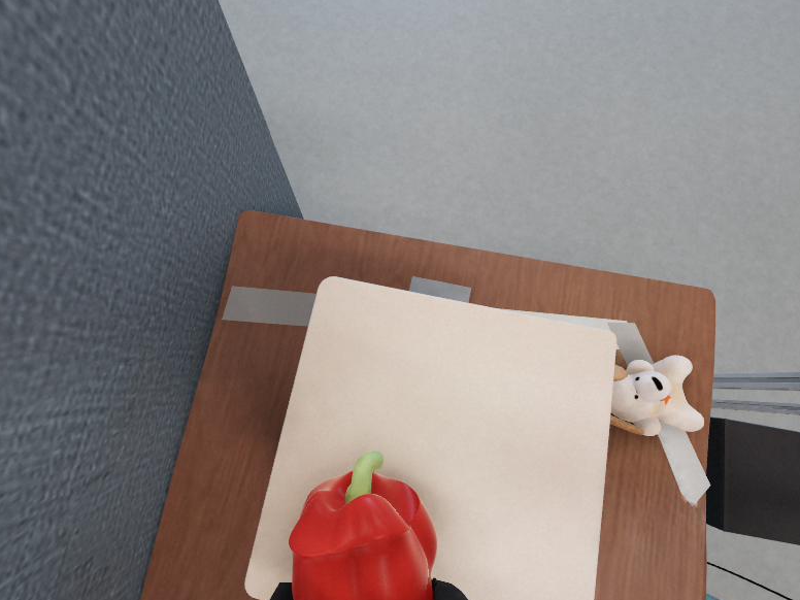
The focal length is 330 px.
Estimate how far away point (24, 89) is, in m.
0.117
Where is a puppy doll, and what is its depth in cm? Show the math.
Pixel: (666, 399)
Edges: (651, 364), (658, 433)
Apparent size = sqrt((658 - 651)^2 + (433 - 364)^2) = 69 px
Actual size ≈ 4.7 cm
Distance from the camera = focal length * actual size / apparent size = 330 * 4.7 / 69 = 22.5 cm
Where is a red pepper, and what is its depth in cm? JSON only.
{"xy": [379, 571], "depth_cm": 9.6}
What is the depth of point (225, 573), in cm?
23.9
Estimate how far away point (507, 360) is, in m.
0.163
